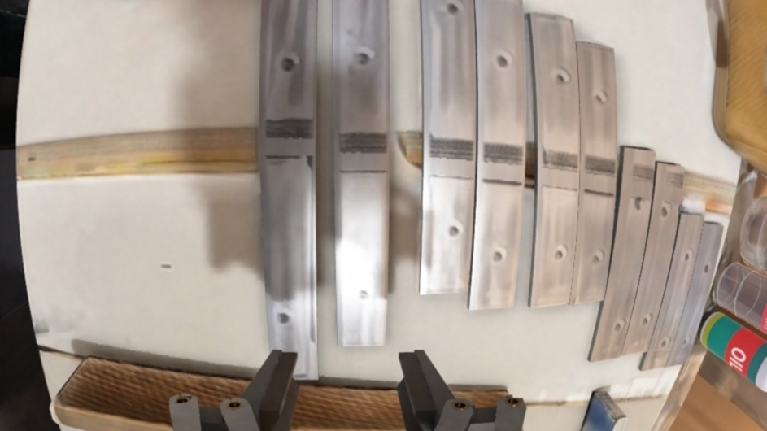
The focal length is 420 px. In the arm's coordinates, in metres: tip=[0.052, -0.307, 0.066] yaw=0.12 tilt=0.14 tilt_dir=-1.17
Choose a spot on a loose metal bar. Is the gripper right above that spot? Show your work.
Loose metal bar: pixel (292, 9)
Going straight down, the gripper lands at: (344, 309)
Offset right in the image ≈ -0.029 m
Offset up in the image ≈ 0.186 m
Image right, in the arm's axes = (cos(yaw), sin(yaw)) = (cos(0.12), sin(0.12)) = (0.993, 0.120)
Image up, in the arm's axes = (-sin(yaw), cos(yaw)) = (-0.120, 0.993)
Move = offset right × image right + offset up × image up = -0.029 × (0.993, 0.120) + 0.186 × (-0.120, 0.993) = (-0.051, 0.181) m
Goal = tip + move = (0.052, -0.307) + (-0.051, 0.181) = (0.001, -0.126) m
Distance to move = √((-0.051)² + 0.181²) = 0.188 m
Lined up (within 0.02 m)? 0.188 ≥ 0.02, so no
